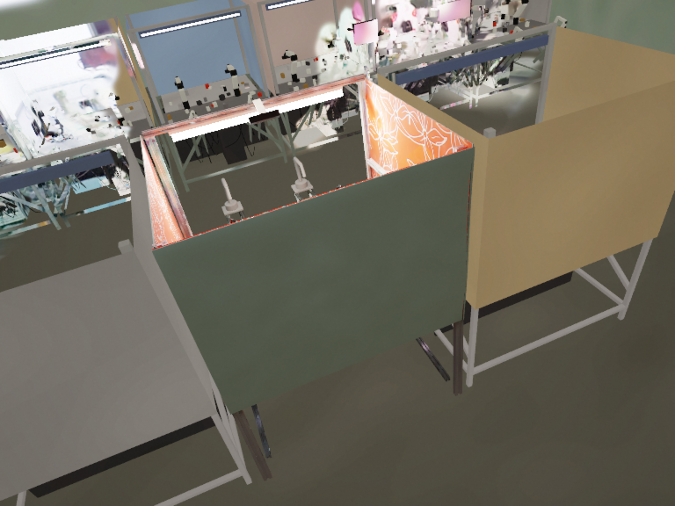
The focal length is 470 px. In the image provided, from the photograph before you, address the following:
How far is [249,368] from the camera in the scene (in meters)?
2.06

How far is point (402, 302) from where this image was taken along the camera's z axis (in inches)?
86.68

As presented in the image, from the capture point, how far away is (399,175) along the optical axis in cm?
179.1

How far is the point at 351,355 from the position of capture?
228.1cm

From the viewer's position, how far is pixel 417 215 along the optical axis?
6.375 feet

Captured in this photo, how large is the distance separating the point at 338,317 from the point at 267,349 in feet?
1.12

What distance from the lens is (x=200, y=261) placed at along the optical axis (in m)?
1.67

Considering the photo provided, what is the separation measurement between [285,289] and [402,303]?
61.5 centimetres

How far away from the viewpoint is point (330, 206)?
1755 mm

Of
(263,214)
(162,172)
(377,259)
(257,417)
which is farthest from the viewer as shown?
(257,417)

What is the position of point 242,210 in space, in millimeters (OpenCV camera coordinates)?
(-709, -317, 3467)

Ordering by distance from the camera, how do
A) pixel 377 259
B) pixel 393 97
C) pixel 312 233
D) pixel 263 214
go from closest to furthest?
pixel 263 214, pixel 312 233, pixel 377 259, pixel 393 97

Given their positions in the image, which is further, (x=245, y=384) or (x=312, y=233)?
(x=245, y=384)

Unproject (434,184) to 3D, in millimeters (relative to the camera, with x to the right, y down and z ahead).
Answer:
(392, -275, 1883)

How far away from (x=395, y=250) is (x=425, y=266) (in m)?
0.21

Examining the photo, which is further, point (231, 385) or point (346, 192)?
point (231, 385)

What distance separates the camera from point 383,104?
2500 mm

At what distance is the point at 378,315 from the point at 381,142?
41.88 inches

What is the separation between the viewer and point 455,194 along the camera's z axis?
1954mm

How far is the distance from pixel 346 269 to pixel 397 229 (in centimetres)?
27.0

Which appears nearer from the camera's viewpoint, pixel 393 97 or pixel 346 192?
pixel 346 192

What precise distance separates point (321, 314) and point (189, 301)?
57.3 centimetres

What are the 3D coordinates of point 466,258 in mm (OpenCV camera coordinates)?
(607, 27, 2199)
